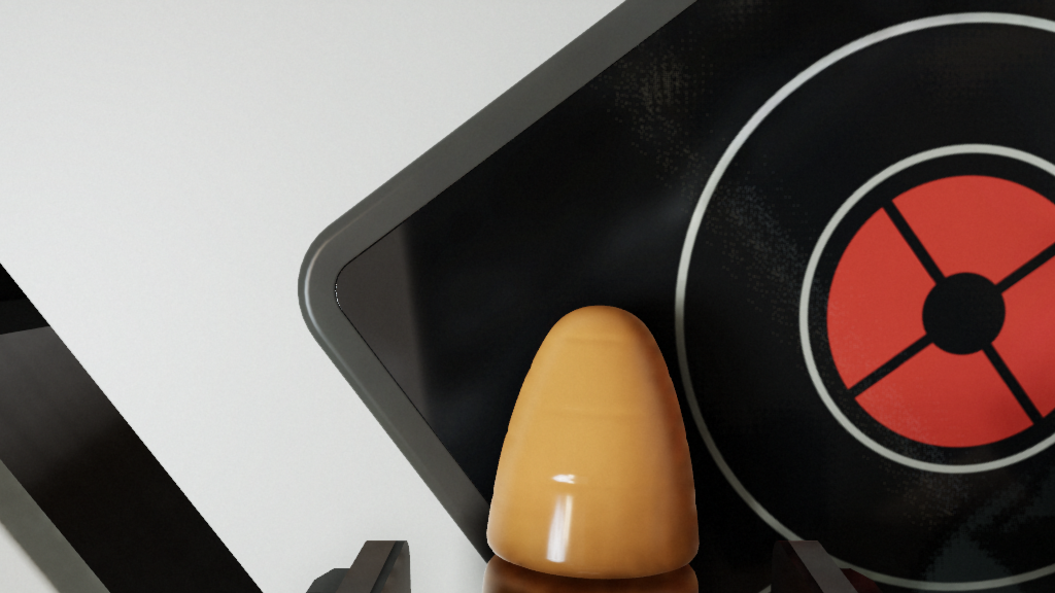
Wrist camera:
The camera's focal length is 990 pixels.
Question: Width across the toy carrot at pixel (598,461), please.
1. 3.0 cm
2. 1.6 cm
Answer: 1. 3.0 cm

Question: Before I go further, how long is the toy carrot at pixel (598,461)?
1. 11.5 cm
2. 2.7 cm
3. 7.1 cm
4. 4.4 cm
Answer: 4. 4.4 cm

